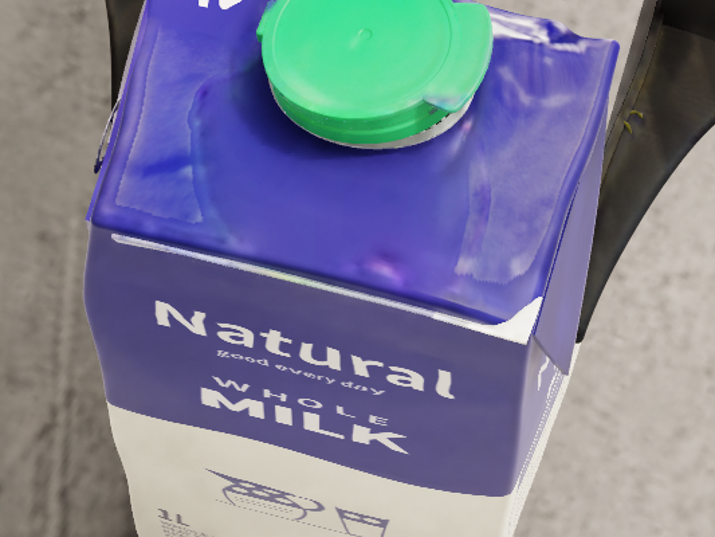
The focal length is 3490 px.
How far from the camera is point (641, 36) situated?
594mm

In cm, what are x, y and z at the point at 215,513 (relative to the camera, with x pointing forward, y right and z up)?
(66.6, -2.7, -4.7)

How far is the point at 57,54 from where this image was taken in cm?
75.0

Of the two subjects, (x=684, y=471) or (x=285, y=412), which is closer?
(x=285, y=412)

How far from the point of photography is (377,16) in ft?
1.74

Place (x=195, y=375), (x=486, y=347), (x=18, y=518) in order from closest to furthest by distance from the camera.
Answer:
(x=486, y=347)
(x=195, y=375)
(x=18, y=518)

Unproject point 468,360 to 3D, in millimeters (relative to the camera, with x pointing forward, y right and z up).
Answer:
(537, 17, -14)

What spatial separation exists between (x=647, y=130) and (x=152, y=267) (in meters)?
0.10

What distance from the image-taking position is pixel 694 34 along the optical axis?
587mm

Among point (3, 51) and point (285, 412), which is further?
point (3, 51)

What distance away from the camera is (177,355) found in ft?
1.87

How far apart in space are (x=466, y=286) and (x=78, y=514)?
218 millimetres

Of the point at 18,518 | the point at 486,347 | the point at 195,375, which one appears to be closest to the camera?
the point at 486,347

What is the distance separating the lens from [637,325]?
73.5cm

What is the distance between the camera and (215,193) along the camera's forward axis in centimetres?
52.6

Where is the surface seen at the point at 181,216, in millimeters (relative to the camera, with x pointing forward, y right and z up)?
(524, -26, 8)

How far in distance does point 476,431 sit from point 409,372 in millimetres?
25

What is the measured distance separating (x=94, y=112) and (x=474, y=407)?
0.21 meters

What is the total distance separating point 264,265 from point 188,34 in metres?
0.04

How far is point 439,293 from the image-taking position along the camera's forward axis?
518 millimetres

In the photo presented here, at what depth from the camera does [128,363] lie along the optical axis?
1.909 ft

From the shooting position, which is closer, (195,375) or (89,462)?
(195,375)
